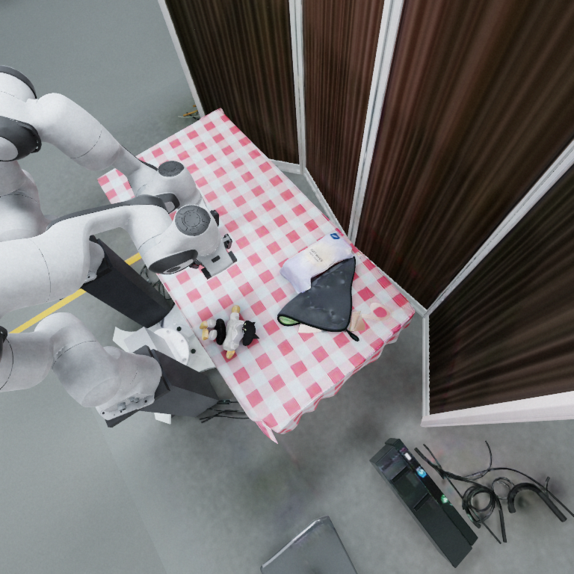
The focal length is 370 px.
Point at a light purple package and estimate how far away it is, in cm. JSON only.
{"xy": [298, 266], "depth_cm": 123.4}
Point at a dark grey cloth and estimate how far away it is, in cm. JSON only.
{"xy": [318, 306], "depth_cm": 122.9}
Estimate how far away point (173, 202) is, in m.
1.082
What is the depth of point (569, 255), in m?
0.788
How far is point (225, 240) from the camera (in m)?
1.008
